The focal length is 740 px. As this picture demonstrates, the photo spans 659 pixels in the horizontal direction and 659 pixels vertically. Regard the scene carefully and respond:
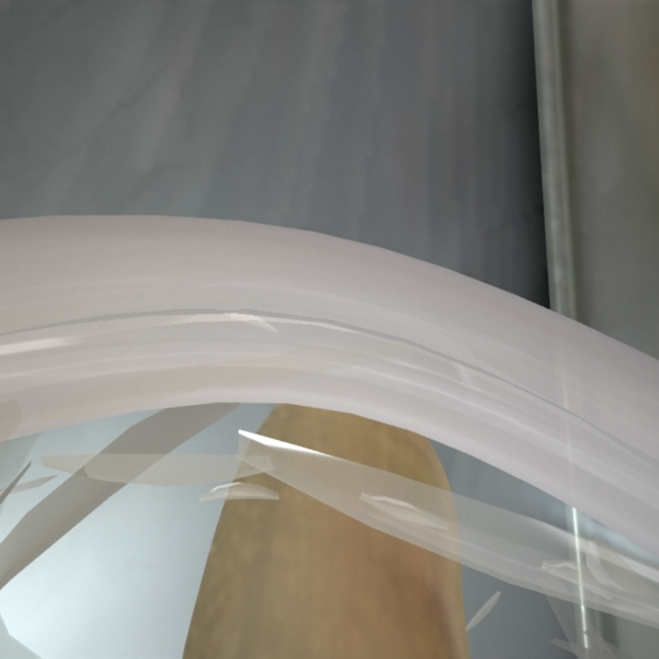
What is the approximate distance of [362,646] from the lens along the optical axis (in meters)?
0.068

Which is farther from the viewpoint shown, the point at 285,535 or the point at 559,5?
the point at 559,5

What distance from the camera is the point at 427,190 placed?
0.266m

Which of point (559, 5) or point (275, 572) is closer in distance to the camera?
point (275, 572)

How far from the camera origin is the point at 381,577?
7.6cm

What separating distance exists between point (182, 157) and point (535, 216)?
129 mm

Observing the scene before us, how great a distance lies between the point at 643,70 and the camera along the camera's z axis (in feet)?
0.861

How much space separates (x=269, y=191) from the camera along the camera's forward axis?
26.7cm

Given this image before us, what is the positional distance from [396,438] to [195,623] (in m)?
0.043

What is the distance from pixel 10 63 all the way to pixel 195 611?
9.90 inches

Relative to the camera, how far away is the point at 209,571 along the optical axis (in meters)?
0.085

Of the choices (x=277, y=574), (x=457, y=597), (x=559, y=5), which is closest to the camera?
(x=277, y=574)

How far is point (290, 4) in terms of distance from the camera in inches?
10.60

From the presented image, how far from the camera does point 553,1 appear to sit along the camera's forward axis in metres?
0.247

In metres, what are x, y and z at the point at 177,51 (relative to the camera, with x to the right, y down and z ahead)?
(-0.056, -0.101, 0.270)

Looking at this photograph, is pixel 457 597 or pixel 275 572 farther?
pixel 457 597

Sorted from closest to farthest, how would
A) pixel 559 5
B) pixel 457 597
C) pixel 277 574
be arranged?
pixel 277 574 → pixel 457 597 → pixel 559 5

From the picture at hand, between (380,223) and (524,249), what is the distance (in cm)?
5.2

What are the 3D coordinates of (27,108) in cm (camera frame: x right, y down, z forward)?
(-11.0, -8.1, 27.1)

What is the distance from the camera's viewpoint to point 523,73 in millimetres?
266

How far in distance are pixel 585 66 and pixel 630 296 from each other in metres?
0.083

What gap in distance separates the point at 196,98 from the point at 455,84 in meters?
0.094

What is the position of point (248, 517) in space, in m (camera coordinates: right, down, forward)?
(-0.009, 0.022, 0.086)
